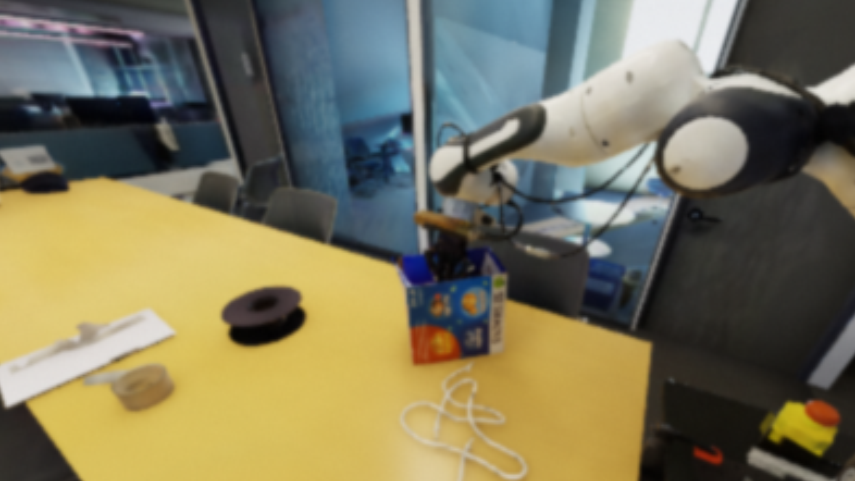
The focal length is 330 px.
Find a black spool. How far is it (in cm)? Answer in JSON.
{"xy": [264, 321], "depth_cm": 85.9}
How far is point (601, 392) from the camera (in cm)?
75.4
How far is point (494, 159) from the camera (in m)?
0.52
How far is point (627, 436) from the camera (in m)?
0.66
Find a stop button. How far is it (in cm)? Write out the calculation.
Position in the image: (792, 434)
Endpoints: (785, 459), (810, 400)
Span in pixels = sqrt((810 - 785)^2 + (459 - 400)^2) = 64 px
Real span: about 11.0 cm
Depth = focal length * real span / span in pixels = 330 * 11.0 / 64 = 56.7 cm
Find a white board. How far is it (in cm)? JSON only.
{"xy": [96, 340], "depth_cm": 87.4}
